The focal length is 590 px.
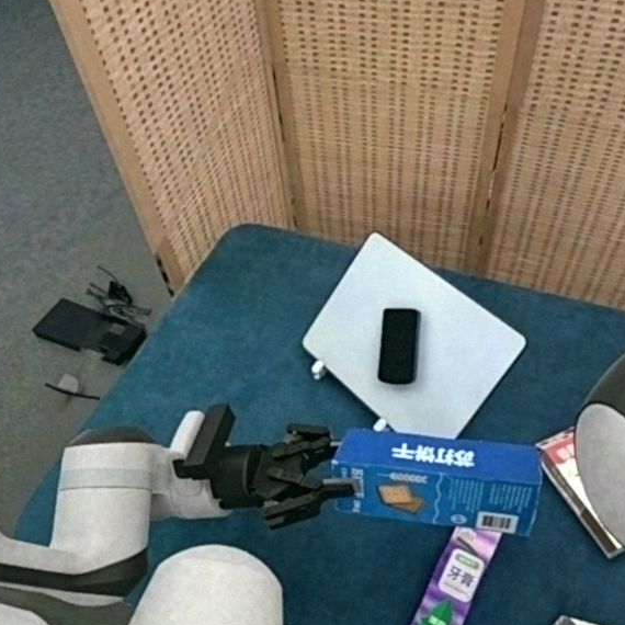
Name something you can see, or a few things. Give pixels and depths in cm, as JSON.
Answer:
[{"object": "purple long box", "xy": [463, 574], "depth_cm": 71.6}, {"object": "white rectangular panel", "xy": [374, 279], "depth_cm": 90.6}, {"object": "blue cookie box", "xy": [476, 491], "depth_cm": 59.6}, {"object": "black rectangular block", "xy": [405, 342], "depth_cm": 83.9}]

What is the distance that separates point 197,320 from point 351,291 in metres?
0.302

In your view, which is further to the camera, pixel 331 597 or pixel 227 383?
pixel 227 383

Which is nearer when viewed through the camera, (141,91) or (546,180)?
(141,91)

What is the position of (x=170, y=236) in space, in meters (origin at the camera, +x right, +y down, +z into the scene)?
(-0.262, -0.141, 1.111)

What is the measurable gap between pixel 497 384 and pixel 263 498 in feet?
1.126

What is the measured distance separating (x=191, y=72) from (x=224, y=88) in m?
0.114

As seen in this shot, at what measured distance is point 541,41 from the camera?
1074mm

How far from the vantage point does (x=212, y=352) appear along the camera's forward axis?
101.4 cm

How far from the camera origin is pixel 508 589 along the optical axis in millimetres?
732

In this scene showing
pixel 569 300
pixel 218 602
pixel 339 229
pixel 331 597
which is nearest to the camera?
pixel 218 602

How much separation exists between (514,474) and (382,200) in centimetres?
100.1

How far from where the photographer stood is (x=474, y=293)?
105.0 centimetres

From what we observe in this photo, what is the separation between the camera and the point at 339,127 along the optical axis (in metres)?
1.355

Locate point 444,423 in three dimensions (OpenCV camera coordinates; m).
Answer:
(0.185, 0.155, 0.812)

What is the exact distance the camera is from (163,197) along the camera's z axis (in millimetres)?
1062

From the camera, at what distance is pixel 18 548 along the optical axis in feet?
1.719

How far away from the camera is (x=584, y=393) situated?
901 mm
